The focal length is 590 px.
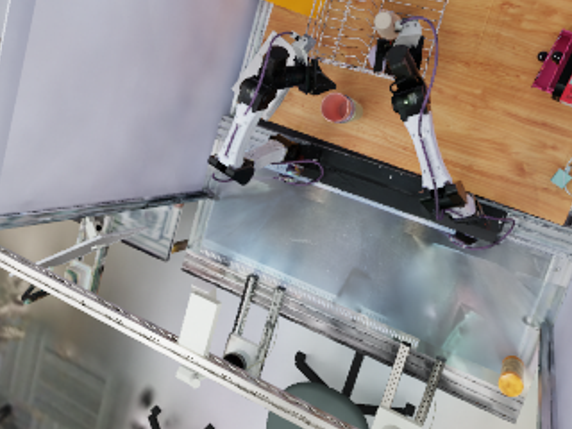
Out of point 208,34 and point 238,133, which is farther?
point 208,34

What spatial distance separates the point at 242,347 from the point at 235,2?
119.7 cm

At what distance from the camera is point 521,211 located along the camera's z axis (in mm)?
1790

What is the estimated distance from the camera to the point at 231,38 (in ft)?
6.601

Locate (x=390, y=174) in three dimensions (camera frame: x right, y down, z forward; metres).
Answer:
(0.335, -0.131, 1.911)

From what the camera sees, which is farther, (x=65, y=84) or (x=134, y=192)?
(x=134, y=192)

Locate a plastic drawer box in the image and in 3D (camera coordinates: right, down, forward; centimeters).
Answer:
(555,84), at (71.5, -34.6, 157.8)

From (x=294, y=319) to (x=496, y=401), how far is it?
27.16 inches

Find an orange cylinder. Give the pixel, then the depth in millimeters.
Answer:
(512, 376), 1669 millimeters

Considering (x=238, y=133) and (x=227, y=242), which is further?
(x=227, y=242)

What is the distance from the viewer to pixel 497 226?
5.835ft

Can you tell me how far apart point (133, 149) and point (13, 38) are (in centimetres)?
49.7

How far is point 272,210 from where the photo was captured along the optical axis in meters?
2.086

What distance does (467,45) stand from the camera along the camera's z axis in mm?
1779

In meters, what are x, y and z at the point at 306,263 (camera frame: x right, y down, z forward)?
(0.069, 0.167, 2.056)

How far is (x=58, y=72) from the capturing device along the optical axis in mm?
1375

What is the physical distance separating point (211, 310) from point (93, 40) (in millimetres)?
792

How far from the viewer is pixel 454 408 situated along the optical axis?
8.796 ft

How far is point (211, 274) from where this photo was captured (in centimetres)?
221.5
